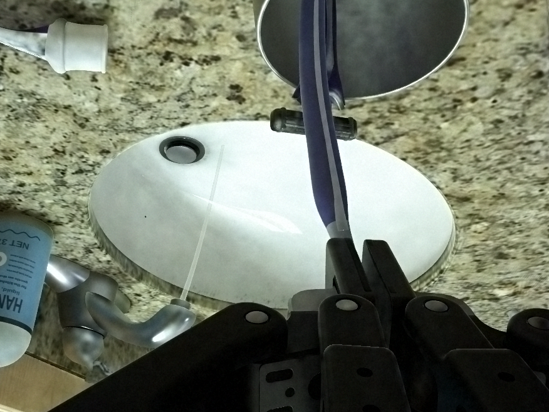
| the toothpaste tube at 32,38 left or right of hand | left |
| the toothpaste tube at 32,38 vert. offset from the gripper axis, wrist cam | up by 5.3 cm |
| end effector approach distance the toothpaste tube at 32,38 | 19.0 cm |
